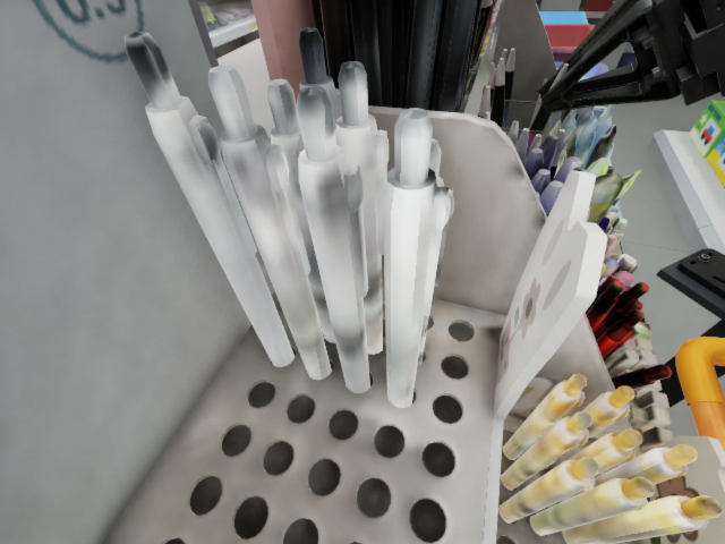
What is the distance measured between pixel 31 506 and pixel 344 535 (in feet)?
0.30

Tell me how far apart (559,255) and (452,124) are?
5.4cm

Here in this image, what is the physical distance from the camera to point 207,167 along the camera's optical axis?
84 mm

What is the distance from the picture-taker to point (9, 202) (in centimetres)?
7.4

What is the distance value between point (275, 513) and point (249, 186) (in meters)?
0.11

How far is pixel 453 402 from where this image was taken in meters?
0.17

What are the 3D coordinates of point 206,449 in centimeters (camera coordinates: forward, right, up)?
(13.3, -6.2, -7.1)

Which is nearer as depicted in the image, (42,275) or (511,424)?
(42,275)

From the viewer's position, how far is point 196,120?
0.250 feet

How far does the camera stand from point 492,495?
0.12 metres

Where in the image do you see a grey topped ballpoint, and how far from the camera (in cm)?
(224, 224), 9.6 cm

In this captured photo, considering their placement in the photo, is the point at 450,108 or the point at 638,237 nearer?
the point at 450,108

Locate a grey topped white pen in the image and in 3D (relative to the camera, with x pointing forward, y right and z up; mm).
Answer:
[408,291], at (84, 12, -5)

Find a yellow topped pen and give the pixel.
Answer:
(563, 515)

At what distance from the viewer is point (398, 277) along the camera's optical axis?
0.08m

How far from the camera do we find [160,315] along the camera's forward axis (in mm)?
119

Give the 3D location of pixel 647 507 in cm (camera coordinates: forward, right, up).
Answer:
(14.7, 12.6, -10.4)

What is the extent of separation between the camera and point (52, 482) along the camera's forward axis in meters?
0.10

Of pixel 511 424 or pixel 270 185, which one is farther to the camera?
pixel 511 424

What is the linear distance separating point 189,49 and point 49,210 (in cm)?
6.7
